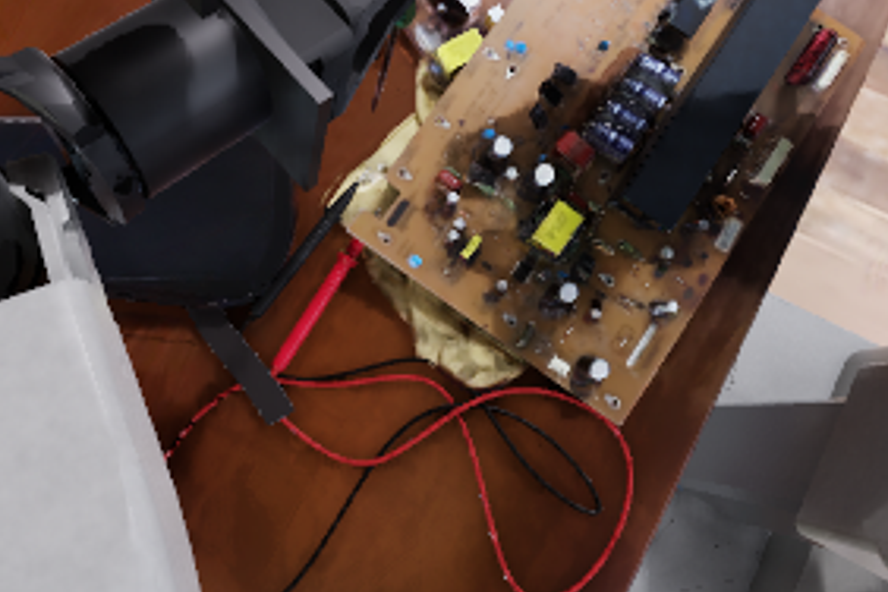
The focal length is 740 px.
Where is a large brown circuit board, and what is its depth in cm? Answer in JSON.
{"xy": [524, 149], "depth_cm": 50.7}
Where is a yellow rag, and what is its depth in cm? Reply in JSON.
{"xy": [436, 341], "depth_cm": 49.8}
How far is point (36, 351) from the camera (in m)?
0.190
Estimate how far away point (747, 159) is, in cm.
51.6
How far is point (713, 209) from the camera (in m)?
0.496
